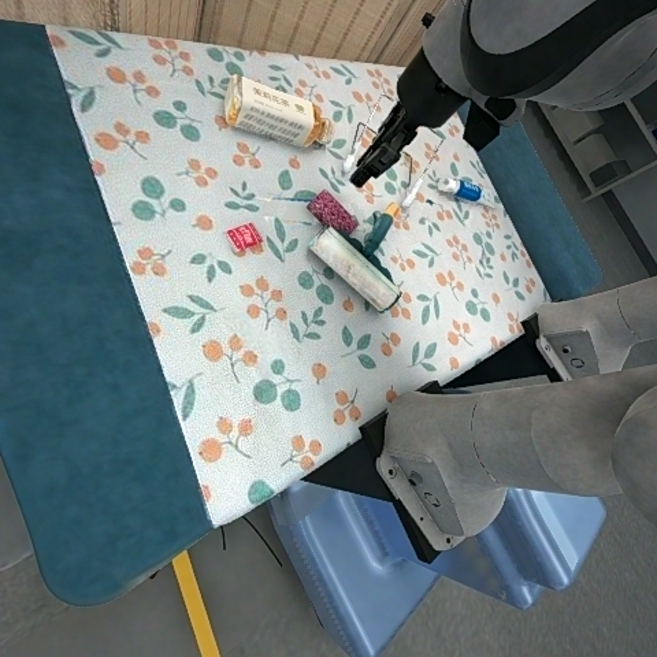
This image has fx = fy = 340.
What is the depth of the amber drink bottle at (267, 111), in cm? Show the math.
Physical size ~ 17.3 cm
Edges: (225, 96), (324, 132)
Apparent size = sqrt((324 - 225)**2 + (132 - 96)**2) = 105 px
Depth = focal length * physical size / apparent size = 340 * 17.3 / 105 = 56.0 cm
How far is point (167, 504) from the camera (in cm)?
37.4
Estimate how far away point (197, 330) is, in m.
0.442
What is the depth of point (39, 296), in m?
0.378
